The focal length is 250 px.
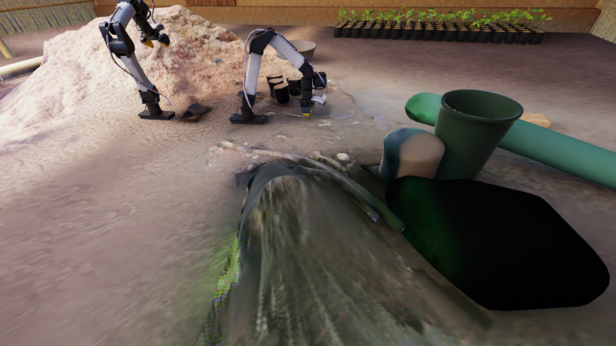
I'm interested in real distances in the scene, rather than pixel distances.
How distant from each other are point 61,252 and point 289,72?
1676 millimetres

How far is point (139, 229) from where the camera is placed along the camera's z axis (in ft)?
2.656

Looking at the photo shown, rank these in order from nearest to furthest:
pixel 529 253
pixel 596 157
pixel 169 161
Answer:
pixel 529 253 → pixel 596 157 → pixel 169 161

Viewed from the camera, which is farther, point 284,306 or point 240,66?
point 240,66

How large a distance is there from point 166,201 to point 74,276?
12.26 inches

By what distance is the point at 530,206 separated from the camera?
0.581 m

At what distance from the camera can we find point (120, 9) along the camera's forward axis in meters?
1.168

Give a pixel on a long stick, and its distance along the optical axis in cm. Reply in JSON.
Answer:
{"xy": [376, 217], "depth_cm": 69.8}

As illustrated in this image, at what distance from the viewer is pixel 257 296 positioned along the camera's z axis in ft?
2.015

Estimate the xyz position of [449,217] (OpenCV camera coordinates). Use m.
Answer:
(0.342, 0.107, 0.603)

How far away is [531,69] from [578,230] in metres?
1.729

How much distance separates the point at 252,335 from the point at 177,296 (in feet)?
0.752

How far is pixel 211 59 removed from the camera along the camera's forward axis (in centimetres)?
185.7

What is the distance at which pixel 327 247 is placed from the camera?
68.8 cm

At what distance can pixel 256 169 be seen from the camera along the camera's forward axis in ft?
3.086

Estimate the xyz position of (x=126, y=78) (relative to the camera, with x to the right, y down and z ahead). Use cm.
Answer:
(-115.0, -59.7, 157.7)

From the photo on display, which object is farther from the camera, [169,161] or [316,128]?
[316,128]

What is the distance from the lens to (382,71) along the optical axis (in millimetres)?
1921

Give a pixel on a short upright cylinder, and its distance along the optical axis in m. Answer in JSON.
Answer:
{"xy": [416, 151], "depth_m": 0.737}
